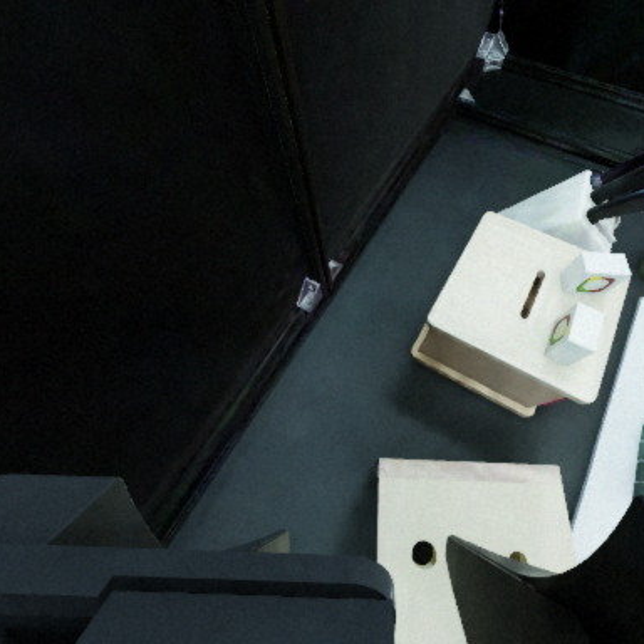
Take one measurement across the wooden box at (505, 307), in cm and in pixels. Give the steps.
Actual size ~ 15.0 cm
Edge pixels: (449, 278), (606, 361)
Apparent size = sqrt((606 - 449)**2 + (361 - 278)**2) = 178 px
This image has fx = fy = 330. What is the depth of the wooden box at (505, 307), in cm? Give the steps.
Distance from the camera = focal length * actual size / apparent size = 330 * 15.0 / 178 = 27.8 cm
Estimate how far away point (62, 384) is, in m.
0.171
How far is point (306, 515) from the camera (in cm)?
32.4
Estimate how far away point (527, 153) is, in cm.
54.1
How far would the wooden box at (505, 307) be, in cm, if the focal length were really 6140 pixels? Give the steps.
Distance from the camera = focal length * actual size / apparent size = 6140 * 15.0 / 178 = 517.4 cm
